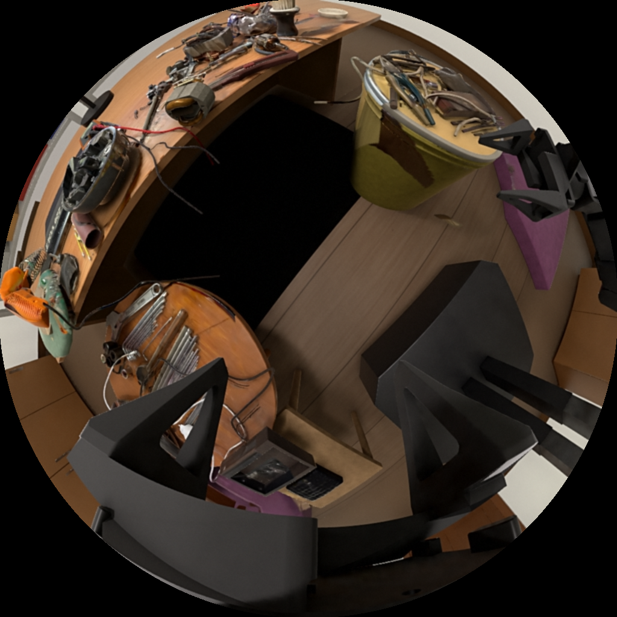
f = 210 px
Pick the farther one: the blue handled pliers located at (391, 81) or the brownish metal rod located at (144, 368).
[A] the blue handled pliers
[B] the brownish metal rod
[B]
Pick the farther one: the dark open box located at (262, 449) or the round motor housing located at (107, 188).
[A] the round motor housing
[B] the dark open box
[B]
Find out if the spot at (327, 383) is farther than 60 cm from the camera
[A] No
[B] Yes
[B]
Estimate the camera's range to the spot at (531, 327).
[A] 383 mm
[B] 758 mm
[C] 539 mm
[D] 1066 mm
[B]
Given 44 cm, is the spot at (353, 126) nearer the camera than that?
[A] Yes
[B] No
[B]
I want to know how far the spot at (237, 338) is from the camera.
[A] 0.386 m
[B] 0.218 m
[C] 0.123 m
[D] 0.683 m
[A]
